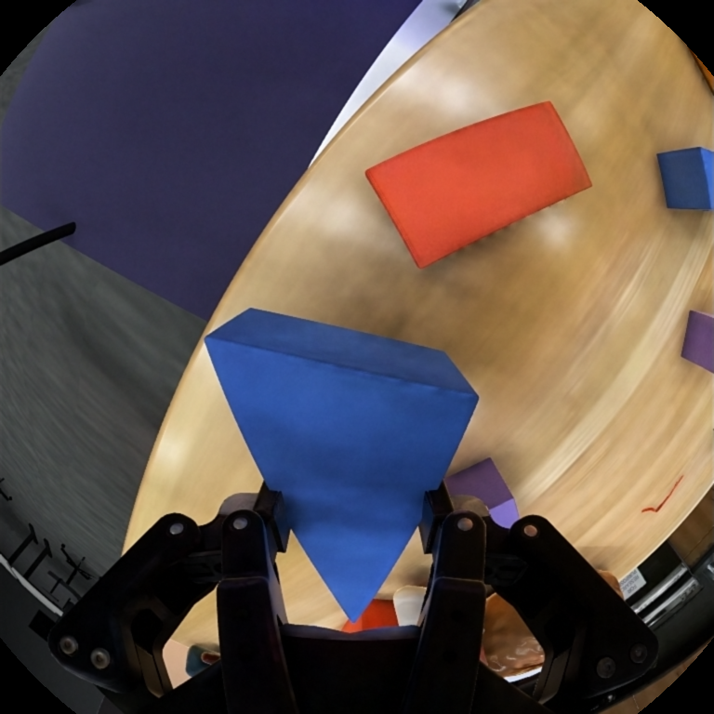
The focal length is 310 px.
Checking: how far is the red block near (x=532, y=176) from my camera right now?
8.2 centimeters.

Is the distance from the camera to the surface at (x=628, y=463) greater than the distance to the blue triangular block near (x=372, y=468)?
Yes.

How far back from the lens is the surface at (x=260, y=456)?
8.5 centimeters.

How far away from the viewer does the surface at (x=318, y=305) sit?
14.0 centimeters.

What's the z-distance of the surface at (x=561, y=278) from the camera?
13.3 centimeters.

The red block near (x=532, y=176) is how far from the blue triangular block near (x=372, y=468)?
10.8 centimeters.

